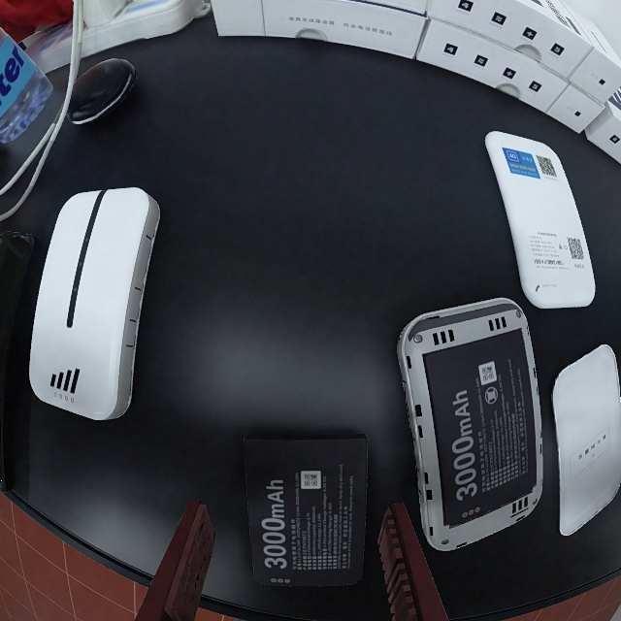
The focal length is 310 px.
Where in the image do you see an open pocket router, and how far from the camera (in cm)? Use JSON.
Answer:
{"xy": [472, 328], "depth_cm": 11.0}

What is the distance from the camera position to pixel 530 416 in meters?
0.103

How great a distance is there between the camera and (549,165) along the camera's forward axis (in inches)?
5.30

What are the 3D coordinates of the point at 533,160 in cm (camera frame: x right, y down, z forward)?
(13.1, -8.8, 13.5)

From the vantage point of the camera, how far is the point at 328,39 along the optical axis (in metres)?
0.152

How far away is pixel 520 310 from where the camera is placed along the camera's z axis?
11.3 cm

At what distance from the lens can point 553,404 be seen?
0.376 ft

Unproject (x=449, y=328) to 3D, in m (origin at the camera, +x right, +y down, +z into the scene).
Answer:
(0.053, 0.007, 0.110)

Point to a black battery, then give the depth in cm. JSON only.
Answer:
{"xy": [302, 549], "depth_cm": 10.3}

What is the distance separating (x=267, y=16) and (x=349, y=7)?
0.182 ft

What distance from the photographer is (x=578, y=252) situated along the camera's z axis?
0.413ft

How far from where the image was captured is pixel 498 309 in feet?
0.366

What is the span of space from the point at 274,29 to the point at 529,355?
24.5 cm

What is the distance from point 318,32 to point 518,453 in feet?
0.863

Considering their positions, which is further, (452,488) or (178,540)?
(452,488)

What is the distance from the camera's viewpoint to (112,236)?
0.377ft

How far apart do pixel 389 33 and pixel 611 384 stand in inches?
10.04

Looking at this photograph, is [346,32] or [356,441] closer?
[356,441]
